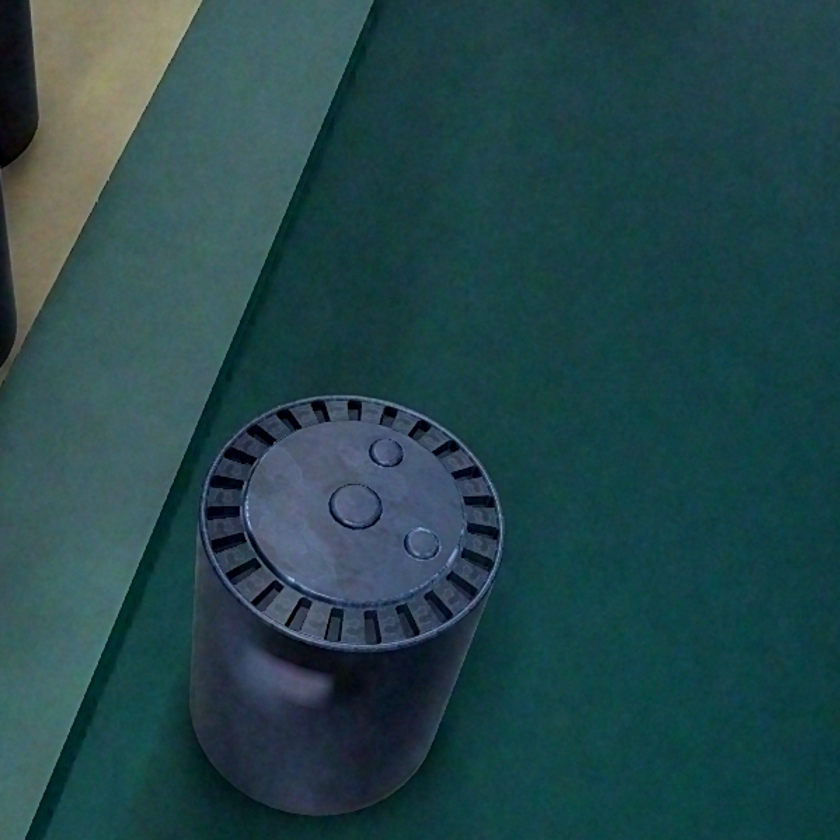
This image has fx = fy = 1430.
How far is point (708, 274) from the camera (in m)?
0.450
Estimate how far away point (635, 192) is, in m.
0.467
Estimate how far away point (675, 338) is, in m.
0.433
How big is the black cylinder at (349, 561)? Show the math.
Physical size ≈ 9.6 cm
Opposite edges: (337, 814), (357, 395)
Size in the image = sqrt((357 - 337)^2 + (814 - 395)^2) = 419 px
